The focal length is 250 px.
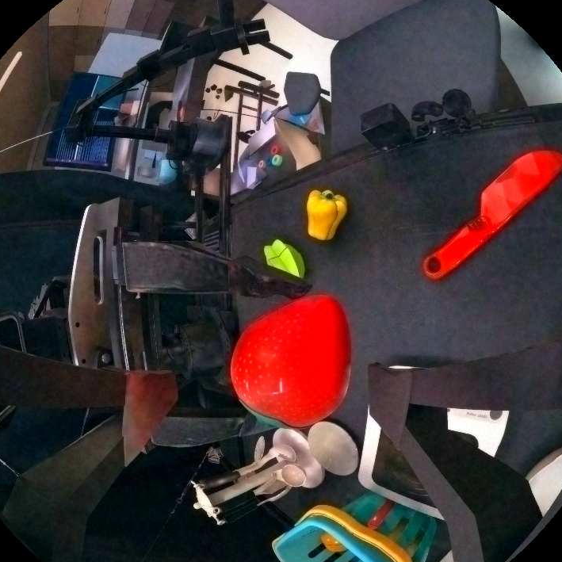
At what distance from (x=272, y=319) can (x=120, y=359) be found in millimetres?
89

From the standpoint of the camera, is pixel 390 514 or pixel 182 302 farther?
pixel 182 302

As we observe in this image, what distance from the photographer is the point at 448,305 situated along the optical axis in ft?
0.680

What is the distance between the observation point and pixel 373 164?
0.869 ft

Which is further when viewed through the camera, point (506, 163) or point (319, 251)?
point (319, 251)

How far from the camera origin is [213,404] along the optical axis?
0.408ft

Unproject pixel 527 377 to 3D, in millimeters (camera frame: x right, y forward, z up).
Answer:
(36, 21, -14)

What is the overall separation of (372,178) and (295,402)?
27.7cm

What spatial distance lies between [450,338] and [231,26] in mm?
526

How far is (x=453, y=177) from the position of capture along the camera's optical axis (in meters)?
0.192

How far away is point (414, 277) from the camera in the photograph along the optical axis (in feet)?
0.778

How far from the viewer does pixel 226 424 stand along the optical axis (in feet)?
0.316

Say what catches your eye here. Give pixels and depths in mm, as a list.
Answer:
- round plate (333,438): 317 mm
- teal basket (298,550): 236 mm
- yellow bell pepper (326,215): 272 mm
- toy knife (505,189): 150 mm

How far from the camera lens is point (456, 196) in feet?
0.636

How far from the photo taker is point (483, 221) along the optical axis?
171 millimetres

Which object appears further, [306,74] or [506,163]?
[306,74]

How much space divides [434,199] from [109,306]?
28.6cm

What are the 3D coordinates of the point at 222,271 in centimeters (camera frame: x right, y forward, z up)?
(-2.2, 9.3, 0.4)
